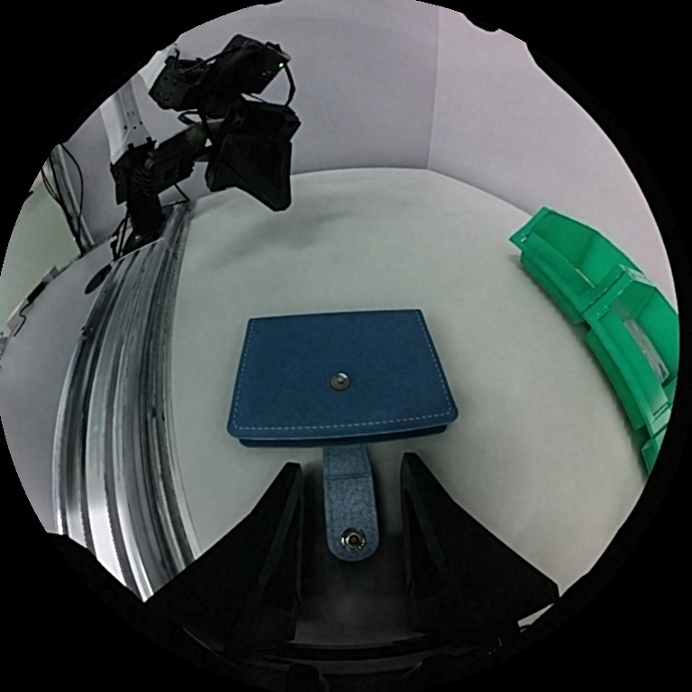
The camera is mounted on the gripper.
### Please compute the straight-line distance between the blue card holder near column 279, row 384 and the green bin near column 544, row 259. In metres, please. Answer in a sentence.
The Euclidean distance from the blue card holder near column 279, row 384 to the green bin near column 544, row 259 measures 0.262 m.

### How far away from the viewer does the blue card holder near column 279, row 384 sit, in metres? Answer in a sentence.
Judging by eye, the blue card holder near column 279, row 384 is 0.109 m from the camera.

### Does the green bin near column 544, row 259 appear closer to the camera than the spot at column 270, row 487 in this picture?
no

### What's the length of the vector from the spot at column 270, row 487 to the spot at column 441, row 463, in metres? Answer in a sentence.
A string stretched from the spot at column 270, row 487 to the spot at column 441, row 463 would measure 0.079 m.

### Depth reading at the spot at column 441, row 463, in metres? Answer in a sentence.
The range from the camera to the spot at column 441, row 463 is 0.102 m.

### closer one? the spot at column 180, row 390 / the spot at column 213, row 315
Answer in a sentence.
Measured from the camera, the closer of the spot at column 180, row 390 and the spot at column 213, row 315 is the spot at column 180, row 390.

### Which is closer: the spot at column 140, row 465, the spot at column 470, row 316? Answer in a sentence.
Comparing how far the spot at column 140, row 465 and the spot at column 470, row 316 are from the camera, the nearer is the spot at column 140, row 465.

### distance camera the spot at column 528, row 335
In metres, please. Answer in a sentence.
The spot at column 528, row 335 sits 0.156 m from the camera.

